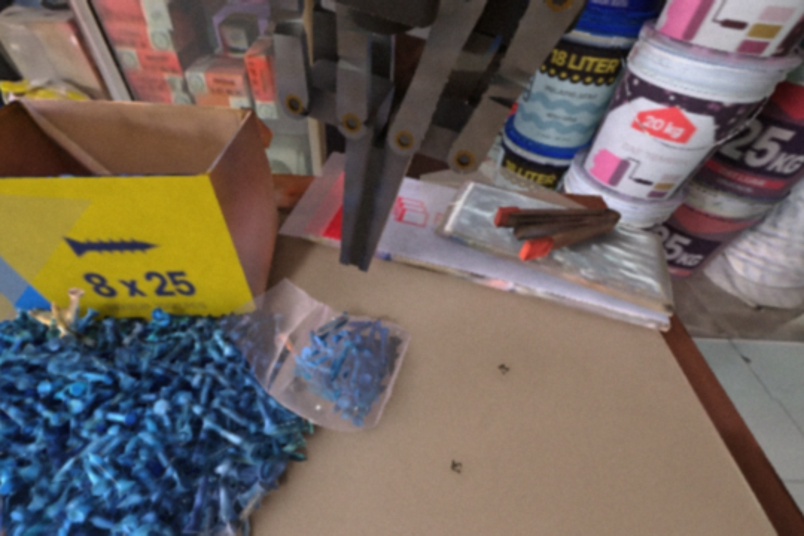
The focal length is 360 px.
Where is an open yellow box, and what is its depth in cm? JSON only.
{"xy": [183, 186], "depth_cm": 16.4}
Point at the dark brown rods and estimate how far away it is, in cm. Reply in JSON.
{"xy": [526, 224], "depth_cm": 26.9}
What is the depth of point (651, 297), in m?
0.24
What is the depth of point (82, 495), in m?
0.16
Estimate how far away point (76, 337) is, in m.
0.20
